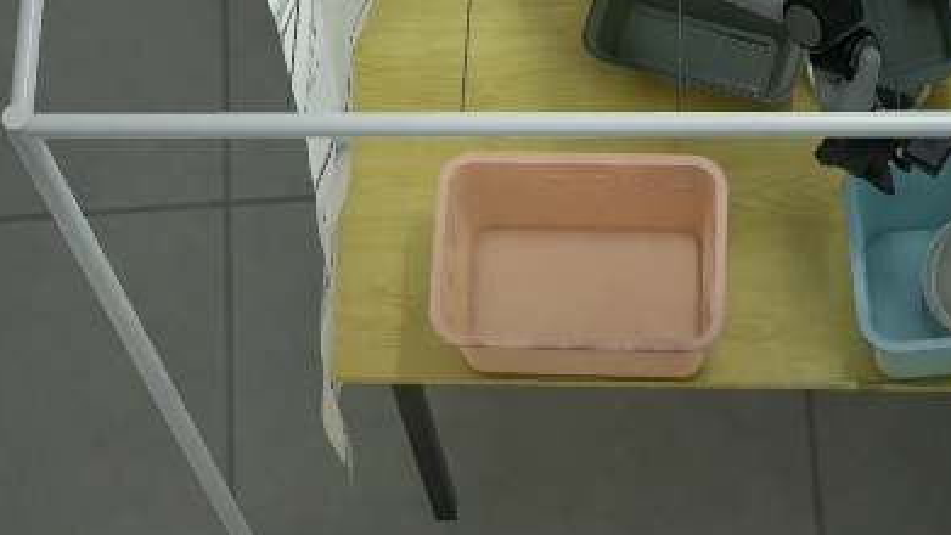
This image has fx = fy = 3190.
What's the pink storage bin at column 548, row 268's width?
0.32 meters
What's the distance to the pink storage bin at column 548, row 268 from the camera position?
3.68 meters from the camera.
